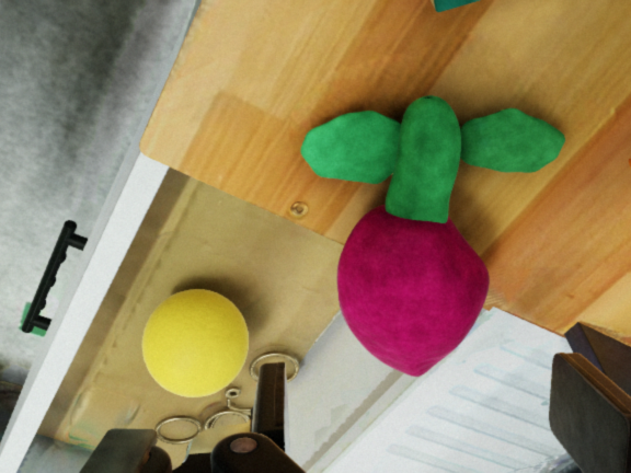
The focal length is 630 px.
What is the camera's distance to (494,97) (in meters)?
0.209

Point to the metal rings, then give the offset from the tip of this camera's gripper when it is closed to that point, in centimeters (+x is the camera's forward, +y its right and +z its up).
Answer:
(236, 411), offset (29.0, -8.4, -8.8)

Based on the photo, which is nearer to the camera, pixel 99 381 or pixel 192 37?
pixel 192 37

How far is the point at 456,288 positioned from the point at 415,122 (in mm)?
56

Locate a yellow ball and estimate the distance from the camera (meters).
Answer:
(191, 321), 0.346 meters

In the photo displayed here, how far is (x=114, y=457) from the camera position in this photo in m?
0.106

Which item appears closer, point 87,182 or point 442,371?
point 442,371

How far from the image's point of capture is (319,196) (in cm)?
23.2

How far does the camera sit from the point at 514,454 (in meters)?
0.340

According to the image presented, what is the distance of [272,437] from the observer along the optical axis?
123mm

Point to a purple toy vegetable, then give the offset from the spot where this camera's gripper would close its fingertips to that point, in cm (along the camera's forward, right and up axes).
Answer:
(386, 272), offset (4.0, -0.3, 2.7)

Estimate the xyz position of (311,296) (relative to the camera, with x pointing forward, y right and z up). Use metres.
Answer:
(0.400, -0.002, -0.038)

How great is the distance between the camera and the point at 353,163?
21.2 centimetres

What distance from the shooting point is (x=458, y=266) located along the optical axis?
208mm

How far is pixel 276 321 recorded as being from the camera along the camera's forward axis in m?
0.414

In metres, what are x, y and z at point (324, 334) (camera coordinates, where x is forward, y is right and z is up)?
(0.434, 0.006, -0.067)

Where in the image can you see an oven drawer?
(41,321)

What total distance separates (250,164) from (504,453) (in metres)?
0.222

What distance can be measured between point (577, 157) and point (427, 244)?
6.7cm

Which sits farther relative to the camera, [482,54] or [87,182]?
[87,182]

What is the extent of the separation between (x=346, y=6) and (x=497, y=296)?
138mm
